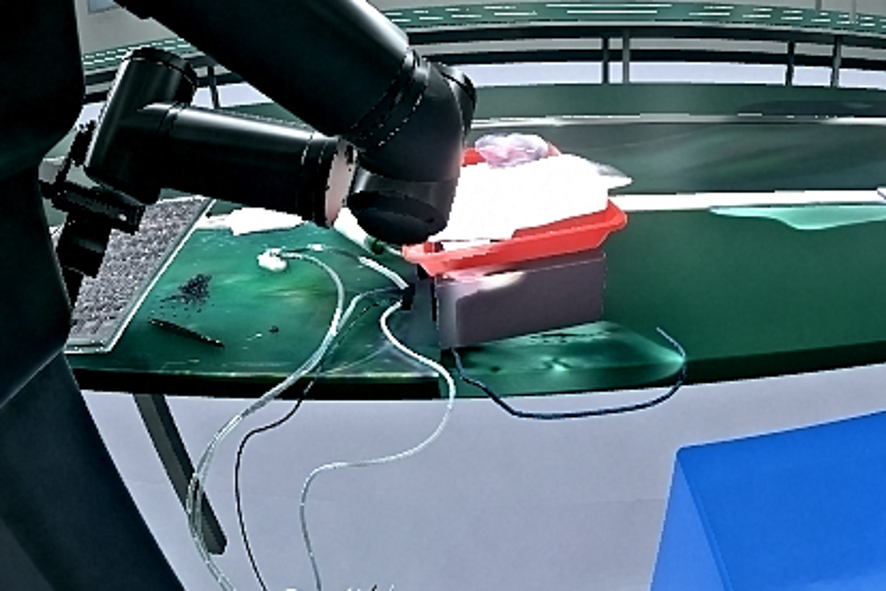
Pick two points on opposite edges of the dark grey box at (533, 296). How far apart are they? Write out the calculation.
Physical size ≈ 17.1 cm
Opposite edges: (432, 306), (603, 290)
Size in the image = √((603 − 432)² + (306 − 290)²) = 172 px
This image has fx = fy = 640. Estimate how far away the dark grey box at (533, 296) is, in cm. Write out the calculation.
Distance = focal length × physical size / size in the image = 640 × 17.1 / 172 = 63.6 cm
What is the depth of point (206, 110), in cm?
49.4
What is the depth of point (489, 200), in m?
0.687
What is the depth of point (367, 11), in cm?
35.6
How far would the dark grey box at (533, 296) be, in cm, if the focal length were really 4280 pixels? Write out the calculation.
Distance = focal length × physical size / size in the image = 4280 × 17.1 / 172 = 425.5 cm
